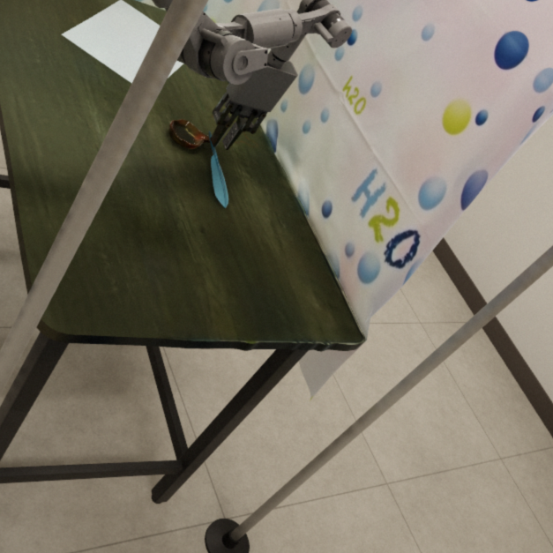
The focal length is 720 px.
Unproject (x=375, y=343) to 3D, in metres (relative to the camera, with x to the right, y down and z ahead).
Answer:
(0.360, 0.244, 2.611)

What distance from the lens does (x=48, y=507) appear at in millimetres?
1584

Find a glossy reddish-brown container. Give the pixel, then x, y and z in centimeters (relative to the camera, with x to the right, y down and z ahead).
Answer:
[185,138], at (-18.0, -27.3, 142.1)

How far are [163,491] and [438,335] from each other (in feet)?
4.997

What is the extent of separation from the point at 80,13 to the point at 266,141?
0.485 meters

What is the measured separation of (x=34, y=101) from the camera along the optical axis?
126.9cm

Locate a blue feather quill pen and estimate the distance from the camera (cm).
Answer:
(218, 179), 139.1 cm

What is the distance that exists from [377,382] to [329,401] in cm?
26.2

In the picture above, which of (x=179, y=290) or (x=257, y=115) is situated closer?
(x=179, y=290)

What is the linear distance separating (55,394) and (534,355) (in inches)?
76.92

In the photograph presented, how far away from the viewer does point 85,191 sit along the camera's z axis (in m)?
0.668

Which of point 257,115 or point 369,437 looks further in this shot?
point 369,437

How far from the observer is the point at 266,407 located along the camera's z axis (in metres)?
2.124

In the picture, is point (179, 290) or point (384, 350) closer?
point (179, 290)

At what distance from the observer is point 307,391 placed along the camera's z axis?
2260 mm

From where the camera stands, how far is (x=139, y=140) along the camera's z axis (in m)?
1.359

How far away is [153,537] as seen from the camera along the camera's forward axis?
166.6 centimetres

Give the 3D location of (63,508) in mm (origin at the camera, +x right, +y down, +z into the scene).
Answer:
(-475, 518, 1600)

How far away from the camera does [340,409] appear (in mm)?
2283
